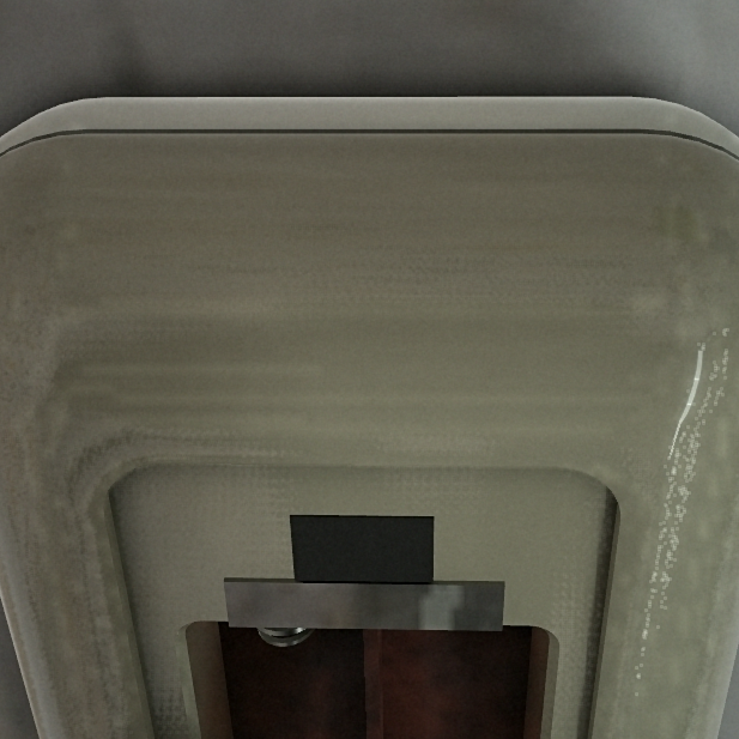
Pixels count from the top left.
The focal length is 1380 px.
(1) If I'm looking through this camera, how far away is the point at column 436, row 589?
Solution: 8 centimetres
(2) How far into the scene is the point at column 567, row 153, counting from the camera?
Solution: 7 centimetres
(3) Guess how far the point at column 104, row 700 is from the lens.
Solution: 8 centimetres
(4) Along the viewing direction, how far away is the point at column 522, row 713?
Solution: 10 centimetres
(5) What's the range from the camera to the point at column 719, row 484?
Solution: 7 centimetres
